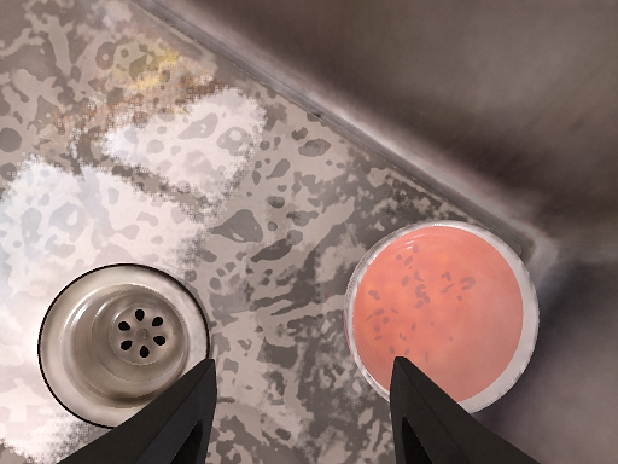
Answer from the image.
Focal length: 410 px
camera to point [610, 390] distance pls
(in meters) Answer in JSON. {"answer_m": 0.20}
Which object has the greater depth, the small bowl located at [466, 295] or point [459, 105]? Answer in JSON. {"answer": "small bowl located at [466, 295]"}
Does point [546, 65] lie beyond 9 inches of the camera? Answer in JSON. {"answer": false}
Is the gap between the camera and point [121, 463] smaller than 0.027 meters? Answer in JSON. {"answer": false}
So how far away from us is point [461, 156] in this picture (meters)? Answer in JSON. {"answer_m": 0.25}
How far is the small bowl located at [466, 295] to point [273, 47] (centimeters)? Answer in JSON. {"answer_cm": 21}
